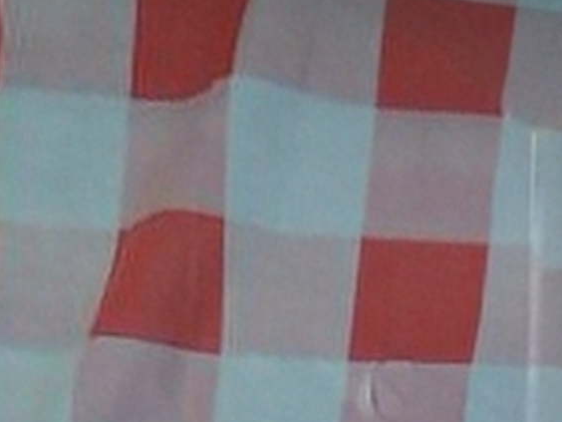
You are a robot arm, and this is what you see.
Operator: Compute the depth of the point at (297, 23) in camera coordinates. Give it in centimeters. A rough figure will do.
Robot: 43 centimeters
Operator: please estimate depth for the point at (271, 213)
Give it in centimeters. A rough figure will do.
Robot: 44 centimeters
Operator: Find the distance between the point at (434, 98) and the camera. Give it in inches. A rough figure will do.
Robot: 17 inches
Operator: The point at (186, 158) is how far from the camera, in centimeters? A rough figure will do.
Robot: 44 centimeters
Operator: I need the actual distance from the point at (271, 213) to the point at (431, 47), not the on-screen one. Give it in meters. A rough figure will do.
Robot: 0.07 meters
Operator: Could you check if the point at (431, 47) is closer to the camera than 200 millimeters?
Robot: No
